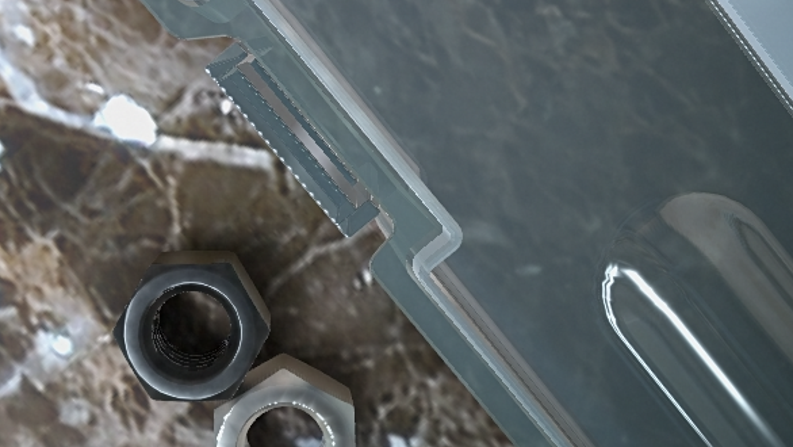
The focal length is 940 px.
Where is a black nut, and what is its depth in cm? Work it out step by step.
Pixel: (228, 274)
Opposite edges: (152, 399), (235, 254)
Apparent span = √((235 − 152)² + (399 − 254)²) = 167 px
Real span ≈ 2.5 cm
Depth = focal length × real span ÷ apparent span = 940 × 2.5 ÷ 167 = 14.1 cm
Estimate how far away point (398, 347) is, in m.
0.153
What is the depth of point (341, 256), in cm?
15.2
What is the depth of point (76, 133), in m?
0.151
